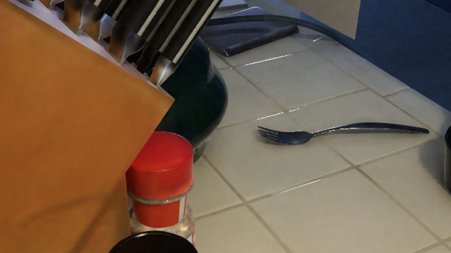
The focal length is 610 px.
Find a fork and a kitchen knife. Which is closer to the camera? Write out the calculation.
Fork: at (285, 140), depth ≈ 56.9 cm
Kitchen knife: at (199, 19), depth ≈ 32.1 cm
Compare the depths: 32.1 < 56.9
Closer to the camera: kitchen knife
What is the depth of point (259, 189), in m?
0.513
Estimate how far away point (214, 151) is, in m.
0.556
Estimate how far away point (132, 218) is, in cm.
38.7
